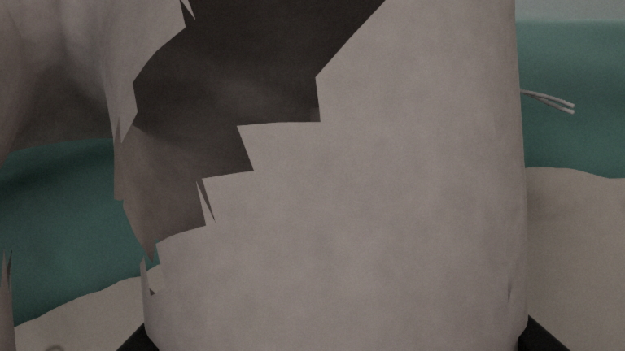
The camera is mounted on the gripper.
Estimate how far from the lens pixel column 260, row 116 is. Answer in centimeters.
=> 18.9 centimeters.
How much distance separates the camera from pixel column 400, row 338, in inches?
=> 3.7 inches.
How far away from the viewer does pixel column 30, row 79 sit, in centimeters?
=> 11.8 centimeters.
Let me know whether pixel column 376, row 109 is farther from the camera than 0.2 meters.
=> No.
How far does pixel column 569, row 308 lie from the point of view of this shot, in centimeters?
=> 33.5 centimeters.
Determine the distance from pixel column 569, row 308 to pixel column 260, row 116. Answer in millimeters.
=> 207 millimeters.
